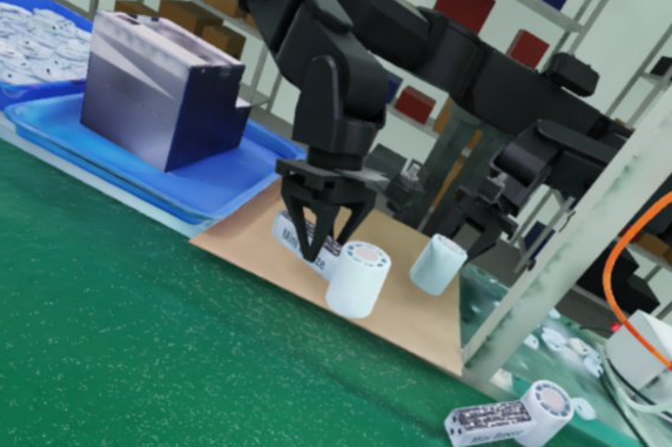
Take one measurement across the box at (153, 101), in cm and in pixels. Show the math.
Physical size ~ 18.0 cm
Edge pixels: (125, 150), (192, 34)
Apparent size = sqrt((192 - 125)**2 + (150 - 34)**2) = 134 px
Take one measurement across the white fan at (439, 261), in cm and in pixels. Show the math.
Physical size ~ 7.3 cm
Edge pixels: (421, 288), (453, 242)
Apparent size = sqrt((453 - 421)**2 + (288 - 242)**2) = 56 px
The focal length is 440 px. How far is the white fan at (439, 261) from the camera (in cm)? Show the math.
Distance from the camera = focal length * physical size / apparent size = 440 * 7.3 / 56 = 57.4 cm
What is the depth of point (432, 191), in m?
1.06
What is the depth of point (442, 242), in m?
0.56
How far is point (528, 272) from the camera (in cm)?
50.1
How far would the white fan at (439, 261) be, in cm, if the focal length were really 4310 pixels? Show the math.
Distance from the camera = focal length * physical size / apparent size = 4310 * 7.3 / 56 = 561.8 cm
